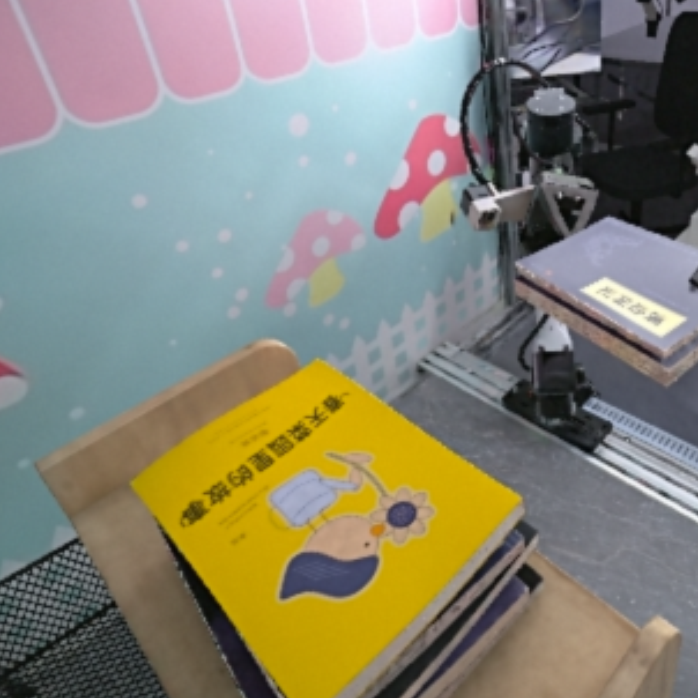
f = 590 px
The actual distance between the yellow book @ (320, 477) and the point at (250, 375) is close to 0.191 metres.
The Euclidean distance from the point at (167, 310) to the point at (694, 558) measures 0.797 metres.
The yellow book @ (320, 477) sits 0.401 metres from the camera.
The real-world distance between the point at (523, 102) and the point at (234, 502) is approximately 1.215 metres.
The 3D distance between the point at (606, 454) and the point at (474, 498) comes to 0.706 metres.
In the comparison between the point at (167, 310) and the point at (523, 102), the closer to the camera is the point at (167, 310).
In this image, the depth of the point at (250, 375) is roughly 0.570 metres.
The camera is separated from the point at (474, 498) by 0.359 metres.
